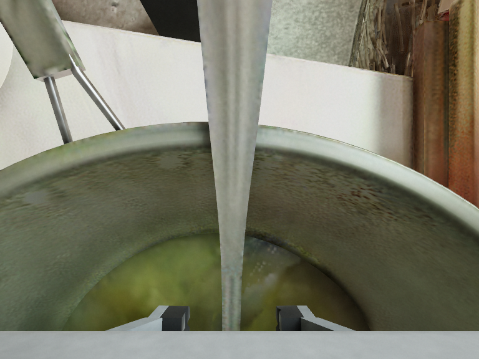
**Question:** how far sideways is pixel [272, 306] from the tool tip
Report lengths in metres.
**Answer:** 0.024 meters right, approximately.

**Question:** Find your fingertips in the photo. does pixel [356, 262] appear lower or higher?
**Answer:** In the photo, pixel [356, 262] appears higher than the fingertips.

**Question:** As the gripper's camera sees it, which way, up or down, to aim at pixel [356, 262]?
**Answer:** It has to go up to point at pixel [356, 262].

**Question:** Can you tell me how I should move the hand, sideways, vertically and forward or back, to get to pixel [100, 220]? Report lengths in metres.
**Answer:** 0.072 meters left, 0.049 meters up and 0.006 meters forward to get there.

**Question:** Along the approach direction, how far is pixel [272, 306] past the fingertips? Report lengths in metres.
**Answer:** Pixel [272, 306] is 0.033 meters ahead.

